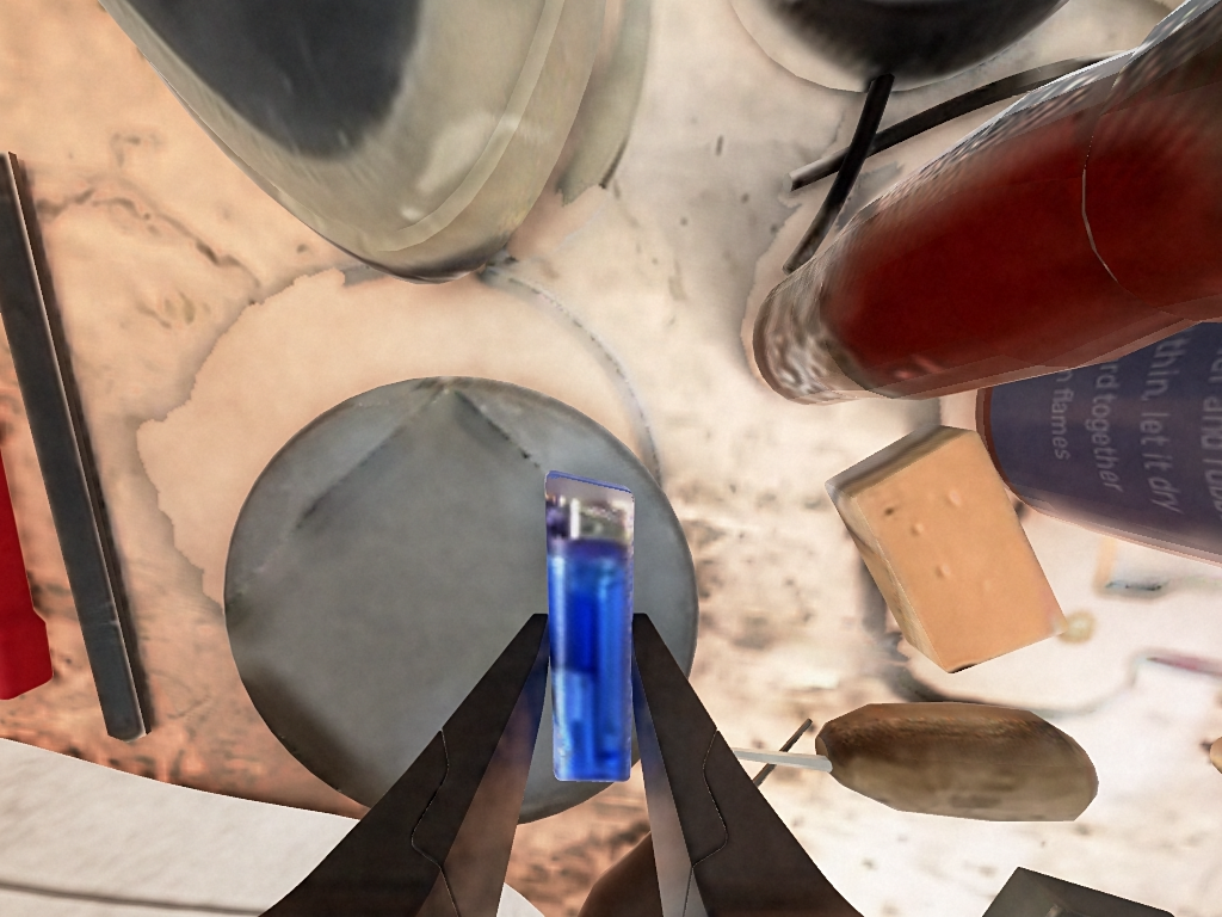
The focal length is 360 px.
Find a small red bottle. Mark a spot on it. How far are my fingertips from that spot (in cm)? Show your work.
Where the fingertips would meet: pixel (586, 629), depth ≈ 9.7 cm
Small red bottle: pixel (1100, 180), depth ≈ 3.3 cm
Forward = object depth − fingertip depth = 3.3 − 9.7 = -6.4 cm
Right of the fingertips ≈ 5.1 cm
Down from the fingertips ≈ -7.0 cm
Distance = √(forward² + right² + down²) = √((-6.4)² + 5.1² + (-7.0)²) = 10.8 cm
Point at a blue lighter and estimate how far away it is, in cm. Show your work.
Pixel: (605, 528)
Edge pixels: (589, 477), (589, 780)
Span in pixels = 780 − 477 = 303 px
Real span ≈ 8.0 cm
Depth = focal length × real span ÷ span in pixels = 360 × 8.0 ÷ 303 = 9.5 cm
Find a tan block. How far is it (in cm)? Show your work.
Pixel: (964, 588)
Edge pixels: (892, 443), (999, 656)
Span in pixels = √((999 − 892)² + (656 − 443)²) = 238 px
Real span ≈ 6.4 cm
Depth = focal length × real span ÷ span in pixels = 360 × 6.4 ÷ 238 = 9.7 cm
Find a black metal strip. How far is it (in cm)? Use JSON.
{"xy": [96, 621], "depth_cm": 11.2}
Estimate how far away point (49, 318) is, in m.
0.102
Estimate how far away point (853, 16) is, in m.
0.079
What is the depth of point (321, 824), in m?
0.116
